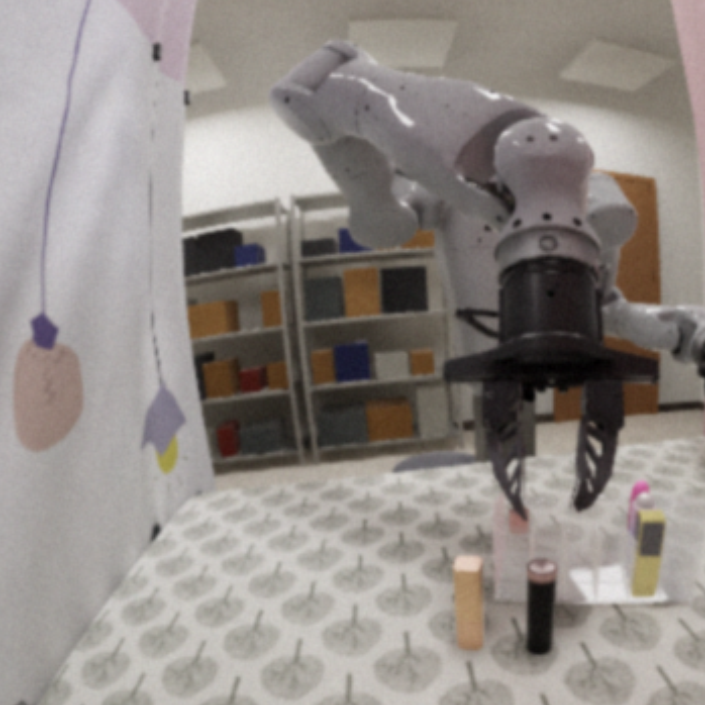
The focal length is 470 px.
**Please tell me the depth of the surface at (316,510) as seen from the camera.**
Roughly 586mm.

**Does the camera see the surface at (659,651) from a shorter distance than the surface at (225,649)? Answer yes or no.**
yes

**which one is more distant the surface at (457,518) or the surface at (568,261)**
The surface at (457,518) is farther.

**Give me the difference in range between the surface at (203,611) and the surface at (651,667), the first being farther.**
by 167mm

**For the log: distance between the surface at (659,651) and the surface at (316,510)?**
The distance is about 447mm.

